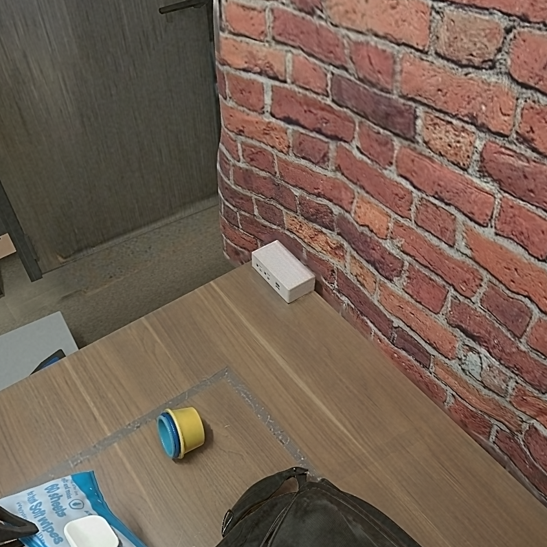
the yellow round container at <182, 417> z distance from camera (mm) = 996
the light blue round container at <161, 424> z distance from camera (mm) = 1034
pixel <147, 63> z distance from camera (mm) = 2179
